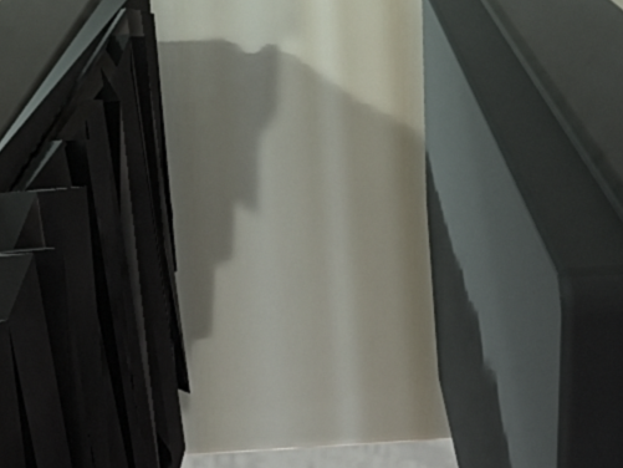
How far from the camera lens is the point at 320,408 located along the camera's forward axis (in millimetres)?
84

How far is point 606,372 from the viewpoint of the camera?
0.04m

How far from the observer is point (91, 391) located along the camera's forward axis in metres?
0.05

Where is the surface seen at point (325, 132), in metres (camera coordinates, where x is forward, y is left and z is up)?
(0.086, -0.001, 0.007)

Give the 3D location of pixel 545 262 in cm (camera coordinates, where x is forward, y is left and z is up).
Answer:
(4.1, -0.8, -0.1)

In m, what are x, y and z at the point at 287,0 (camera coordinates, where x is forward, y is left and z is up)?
(0.087, 0.002, 0.017)

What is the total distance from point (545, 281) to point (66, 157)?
0.02 m

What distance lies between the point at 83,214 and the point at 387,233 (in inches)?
1.52

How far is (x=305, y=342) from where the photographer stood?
0.277ft

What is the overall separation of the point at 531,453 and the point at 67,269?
0.065 ft

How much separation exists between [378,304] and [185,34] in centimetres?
2.4

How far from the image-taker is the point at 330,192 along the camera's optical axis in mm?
86

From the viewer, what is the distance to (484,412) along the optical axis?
6.0cm

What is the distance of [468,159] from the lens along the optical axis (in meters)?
0.06

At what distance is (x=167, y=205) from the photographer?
0.08m

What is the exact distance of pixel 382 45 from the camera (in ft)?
0.28
